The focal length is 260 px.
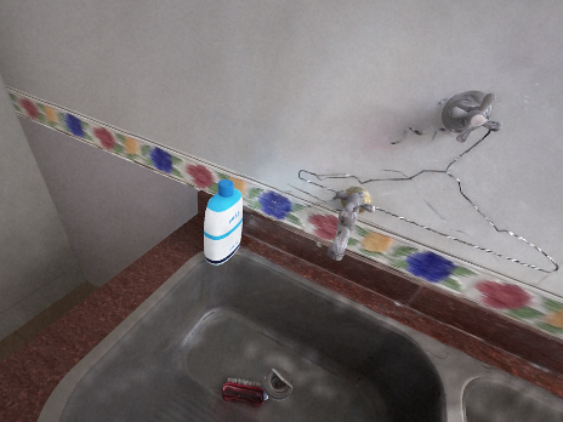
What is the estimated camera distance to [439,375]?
48.2cm

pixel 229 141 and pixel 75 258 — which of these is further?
pixel 75 258

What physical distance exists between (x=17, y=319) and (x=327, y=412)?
142.7cm

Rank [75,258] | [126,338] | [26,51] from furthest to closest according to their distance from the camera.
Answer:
[75,258]
[26,51]
[126,338]

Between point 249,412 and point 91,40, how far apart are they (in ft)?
3.07

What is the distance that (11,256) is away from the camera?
3.417 feet

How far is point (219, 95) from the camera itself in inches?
21.59

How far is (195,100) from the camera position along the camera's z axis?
0.58 meters

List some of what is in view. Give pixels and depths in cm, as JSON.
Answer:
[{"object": "red nail brush", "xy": [240, 388], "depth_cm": 58.4}, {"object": "grey tap", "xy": [342, 228], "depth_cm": 42.9}]

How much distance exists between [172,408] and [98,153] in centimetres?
74.6

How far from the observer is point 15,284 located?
109.3cm

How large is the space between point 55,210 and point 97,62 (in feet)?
2.73

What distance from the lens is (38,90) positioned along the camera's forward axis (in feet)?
2.58

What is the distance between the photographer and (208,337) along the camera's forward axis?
680 mm

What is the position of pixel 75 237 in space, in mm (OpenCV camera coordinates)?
(-973, 124, 1200)

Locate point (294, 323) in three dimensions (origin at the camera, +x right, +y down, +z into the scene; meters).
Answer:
(0.032, 0.287, 0.669)

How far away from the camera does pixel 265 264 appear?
0.62m

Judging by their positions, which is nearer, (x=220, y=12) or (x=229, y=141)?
(x=220, y=12)
